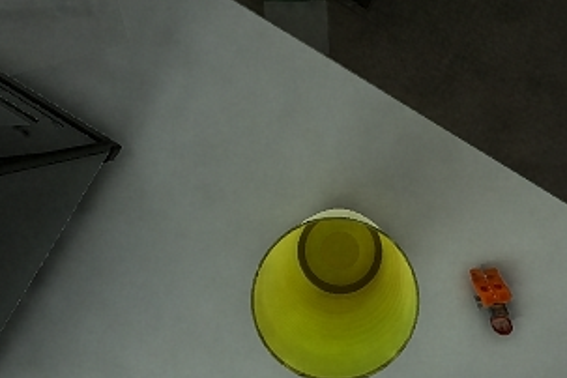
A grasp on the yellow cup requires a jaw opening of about 0.082 m.
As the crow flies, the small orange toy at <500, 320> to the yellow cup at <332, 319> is 0.110 m.
